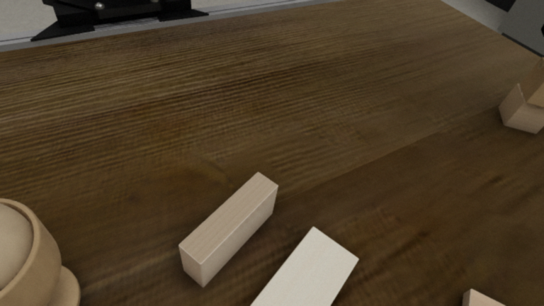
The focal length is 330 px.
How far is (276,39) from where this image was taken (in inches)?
13.77

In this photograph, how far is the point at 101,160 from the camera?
0.22m

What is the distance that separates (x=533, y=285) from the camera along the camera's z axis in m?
0.20

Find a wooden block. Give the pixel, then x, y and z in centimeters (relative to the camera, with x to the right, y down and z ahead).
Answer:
(196,251), at (-3.5, 4.6, 15.4)

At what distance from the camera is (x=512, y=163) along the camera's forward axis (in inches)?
10.40

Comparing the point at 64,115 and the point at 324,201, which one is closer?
the point at 324,201

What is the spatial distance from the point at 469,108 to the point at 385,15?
0.18m

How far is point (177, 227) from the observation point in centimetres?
19.4

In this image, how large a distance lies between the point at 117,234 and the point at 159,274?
1.38 inches

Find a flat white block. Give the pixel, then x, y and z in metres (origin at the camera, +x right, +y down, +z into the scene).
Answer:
(317, 275), at (0.023, 0.062, 0.169)

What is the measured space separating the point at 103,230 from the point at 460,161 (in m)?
0.26

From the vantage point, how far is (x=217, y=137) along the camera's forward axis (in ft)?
0.81

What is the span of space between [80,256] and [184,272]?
56 millimetres

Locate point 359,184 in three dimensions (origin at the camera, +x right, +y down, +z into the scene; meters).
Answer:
(0.061, 0.022, 0.231)

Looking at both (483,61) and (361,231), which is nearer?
(361,231)

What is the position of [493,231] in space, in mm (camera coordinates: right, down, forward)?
(146, 52, 218)

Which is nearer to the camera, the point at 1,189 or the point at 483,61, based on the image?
the point at 1,189

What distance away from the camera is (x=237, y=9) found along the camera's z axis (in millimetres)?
410

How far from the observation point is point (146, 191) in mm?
207
